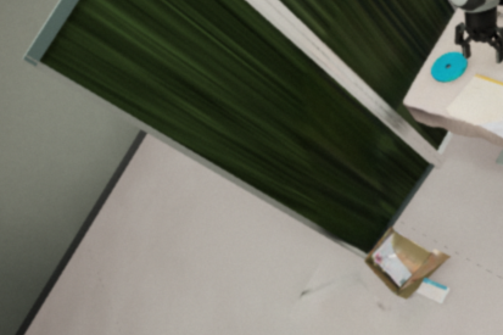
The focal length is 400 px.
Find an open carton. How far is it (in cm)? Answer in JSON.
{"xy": [413, 251], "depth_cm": 191.0}
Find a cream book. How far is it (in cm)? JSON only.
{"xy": [495, 99], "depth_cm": 121.5}
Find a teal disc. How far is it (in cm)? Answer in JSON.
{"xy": [456, 72], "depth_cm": 134.0}
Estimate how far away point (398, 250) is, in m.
1.962
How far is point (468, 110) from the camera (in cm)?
125.9
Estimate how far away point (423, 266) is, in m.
1.733
